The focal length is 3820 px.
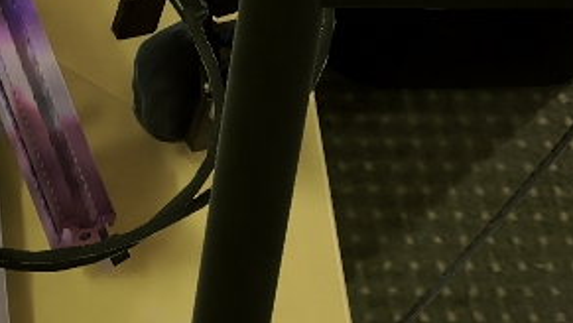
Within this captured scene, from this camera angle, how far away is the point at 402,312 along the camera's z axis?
276.9 cm

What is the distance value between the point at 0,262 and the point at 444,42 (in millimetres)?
1384

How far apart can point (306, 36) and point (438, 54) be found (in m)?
1.583

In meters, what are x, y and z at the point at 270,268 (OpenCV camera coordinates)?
(-0.006, 0.040, 1.416)

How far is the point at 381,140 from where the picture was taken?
288.9cm

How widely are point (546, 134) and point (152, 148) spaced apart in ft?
3.860

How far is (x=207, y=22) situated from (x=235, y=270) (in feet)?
0.980

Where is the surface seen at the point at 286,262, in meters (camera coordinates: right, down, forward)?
(0.000, 0.046, 1.729)

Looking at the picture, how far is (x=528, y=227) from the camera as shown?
284.5 centimetres

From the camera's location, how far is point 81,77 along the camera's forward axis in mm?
1796

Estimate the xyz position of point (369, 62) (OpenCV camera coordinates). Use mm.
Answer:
(63, -76, 2910)

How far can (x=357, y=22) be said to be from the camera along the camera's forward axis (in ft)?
9.475

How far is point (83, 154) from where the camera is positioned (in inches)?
67.29

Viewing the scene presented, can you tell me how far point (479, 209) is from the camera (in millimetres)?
2852

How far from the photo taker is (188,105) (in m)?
1.733

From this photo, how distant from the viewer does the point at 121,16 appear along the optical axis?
5.806 ft

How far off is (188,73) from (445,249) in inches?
43.68
